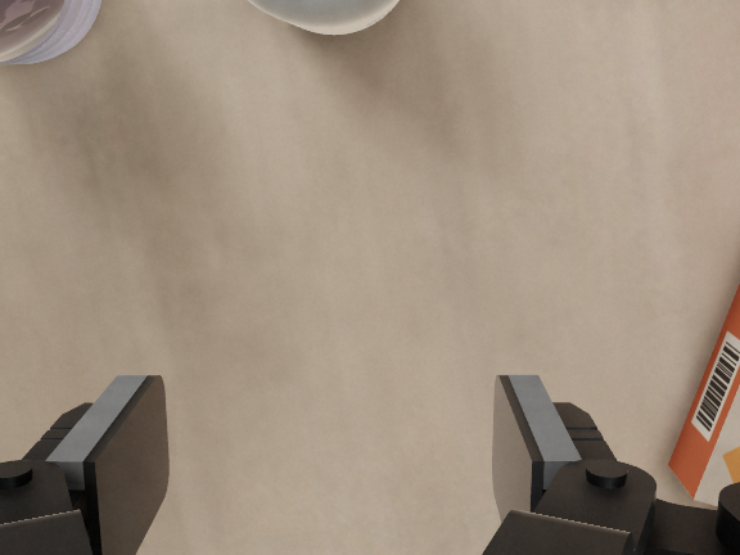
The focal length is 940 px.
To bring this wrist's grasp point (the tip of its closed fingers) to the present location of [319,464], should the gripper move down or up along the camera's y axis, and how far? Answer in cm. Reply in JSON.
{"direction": "down", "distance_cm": 4.3}

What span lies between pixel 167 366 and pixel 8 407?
60 mm

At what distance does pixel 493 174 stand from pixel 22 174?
16.2cm

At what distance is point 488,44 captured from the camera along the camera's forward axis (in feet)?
1.028

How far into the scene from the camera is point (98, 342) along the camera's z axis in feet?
1.103

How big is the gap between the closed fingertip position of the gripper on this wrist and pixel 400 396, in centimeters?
18.6

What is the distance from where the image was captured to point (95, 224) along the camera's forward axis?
32.6 cm

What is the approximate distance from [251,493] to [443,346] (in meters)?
0.092

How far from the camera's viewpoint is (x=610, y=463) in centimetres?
11.5

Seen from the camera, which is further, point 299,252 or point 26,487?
point 299,252

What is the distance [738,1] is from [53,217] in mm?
244

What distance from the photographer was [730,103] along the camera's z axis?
0.319m

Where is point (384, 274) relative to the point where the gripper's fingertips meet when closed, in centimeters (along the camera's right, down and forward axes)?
(1.2, -2.8, 17.4)

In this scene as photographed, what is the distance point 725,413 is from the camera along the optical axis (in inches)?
12.50

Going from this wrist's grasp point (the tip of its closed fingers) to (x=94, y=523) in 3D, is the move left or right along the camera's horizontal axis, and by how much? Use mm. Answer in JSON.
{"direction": "left", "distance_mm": 30}

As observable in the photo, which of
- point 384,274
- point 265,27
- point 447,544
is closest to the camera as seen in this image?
point 265,27

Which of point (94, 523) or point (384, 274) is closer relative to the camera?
point (94, 523)

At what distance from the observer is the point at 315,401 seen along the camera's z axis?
13.48 inches

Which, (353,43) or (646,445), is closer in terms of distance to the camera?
(353,43)

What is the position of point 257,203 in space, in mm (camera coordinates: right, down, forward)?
(-39, -26, 325)

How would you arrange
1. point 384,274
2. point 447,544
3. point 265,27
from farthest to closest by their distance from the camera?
point 447,544, point 384,274, point 265,27

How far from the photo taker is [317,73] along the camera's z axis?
0.315 meters

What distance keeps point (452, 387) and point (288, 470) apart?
0.226 feet

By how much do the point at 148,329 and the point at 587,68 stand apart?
178 millimetres

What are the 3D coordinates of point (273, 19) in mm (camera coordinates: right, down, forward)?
(-32, -85, 311)

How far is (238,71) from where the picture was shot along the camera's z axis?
1.032 feet

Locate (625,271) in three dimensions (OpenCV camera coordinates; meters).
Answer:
(0.091, -0.002, 0.332)
